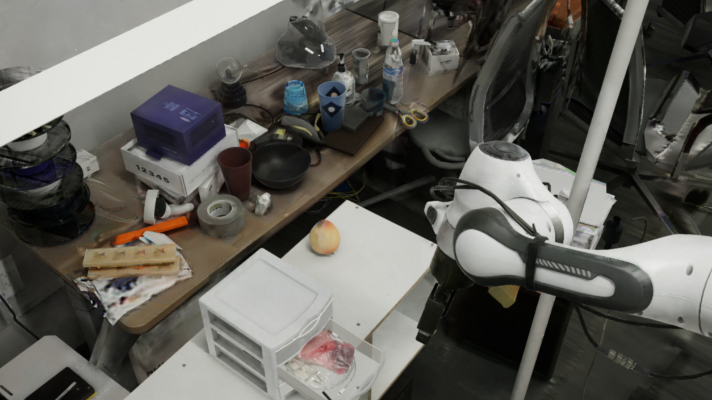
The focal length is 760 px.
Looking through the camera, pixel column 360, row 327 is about 1.6 m away.
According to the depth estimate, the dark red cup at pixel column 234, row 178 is 2.0 m from the camera.
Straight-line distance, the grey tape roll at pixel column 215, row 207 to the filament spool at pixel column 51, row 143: 0.4 m.
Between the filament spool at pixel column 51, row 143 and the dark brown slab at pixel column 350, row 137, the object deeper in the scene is the dark brown slab.
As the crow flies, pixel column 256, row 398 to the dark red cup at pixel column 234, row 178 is 0.7 m.
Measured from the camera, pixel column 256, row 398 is 1.5 m away.
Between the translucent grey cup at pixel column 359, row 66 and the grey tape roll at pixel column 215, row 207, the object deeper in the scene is the translucent grey cup.
